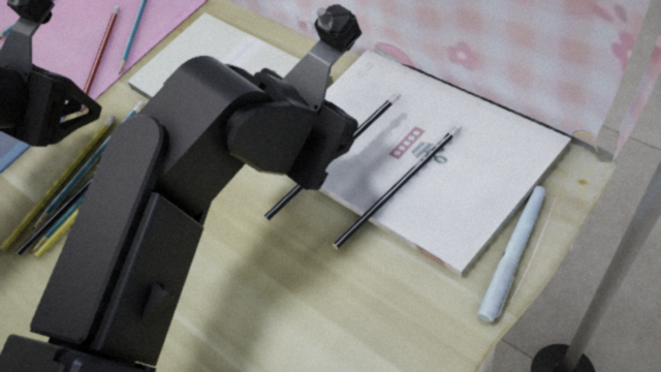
The light blue pen at pixel (527,216) lies at roughly 0.55 meters from the camera.
Between the yellow pencil at pixel (21,223) and the teal pencil at pixel (128,42), the one that lies farther from the camera is the teal pencil.
Looking at the spot at pixel (62,268) and the spot at pixel (475,328), the camera sits closer to the spot at pixel (62,268).
